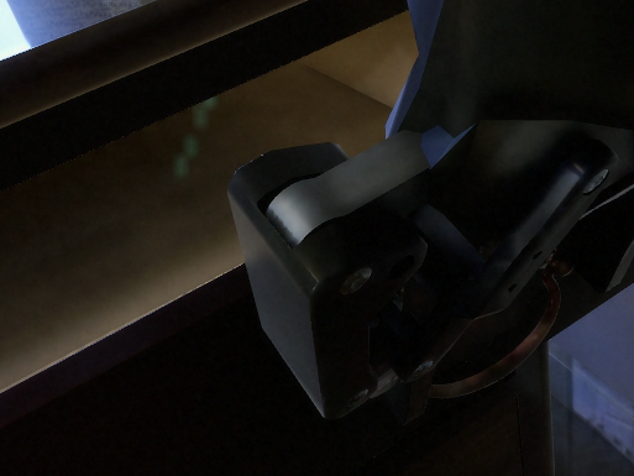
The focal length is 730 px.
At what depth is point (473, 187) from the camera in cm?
12.0

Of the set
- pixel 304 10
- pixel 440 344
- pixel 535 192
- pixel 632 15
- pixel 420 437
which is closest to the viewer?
pixel 632 15

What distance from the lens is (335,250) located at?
0.361 ft

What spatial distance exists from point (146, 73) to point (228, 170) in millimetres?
126

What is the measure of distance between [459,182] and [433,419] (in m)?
0.356

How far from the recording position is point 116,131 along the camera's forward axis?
26.4 cm

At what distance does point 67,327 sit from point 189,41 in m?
0.134

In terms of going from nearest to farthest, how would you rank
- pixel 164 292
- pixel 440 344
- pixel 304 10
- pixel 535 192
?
1. pixel 535 192
2. pixel 440 344
3. pixel 304 10
4. pixel 164 292

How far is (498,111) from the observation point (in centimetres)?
10.7

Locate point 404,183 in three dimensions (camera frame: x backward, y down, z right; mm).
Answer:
(-119, -9, 14)

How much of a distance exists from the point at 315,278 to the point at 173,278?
0.714 ft

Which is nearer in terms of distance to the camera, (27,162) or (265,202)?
(265,202)

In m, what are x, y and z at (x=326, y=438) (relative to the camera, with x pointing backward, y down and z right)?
(-0.219, 0.060, 0.003)

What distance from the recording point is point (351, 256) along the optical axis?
0.358 feet

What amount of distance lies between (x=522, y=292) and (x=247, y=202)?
143 millimetres

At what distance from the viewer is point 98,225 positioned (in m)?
0.367

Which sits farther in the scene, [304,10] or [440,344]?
[304,10]

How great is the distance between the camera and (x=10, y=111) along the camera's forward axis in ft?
0.743

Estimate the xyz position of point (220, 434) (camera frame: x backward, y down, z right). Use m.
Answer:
(-0.196, 0.052, -0.026)

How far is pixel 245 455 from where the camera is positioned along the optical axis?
20.4cm

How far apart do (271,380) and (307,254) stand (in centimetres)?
9.4

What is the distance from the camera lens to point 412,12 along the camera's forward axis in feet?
0.390

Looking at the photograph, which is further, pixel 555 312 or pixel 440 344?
pixel 555 312
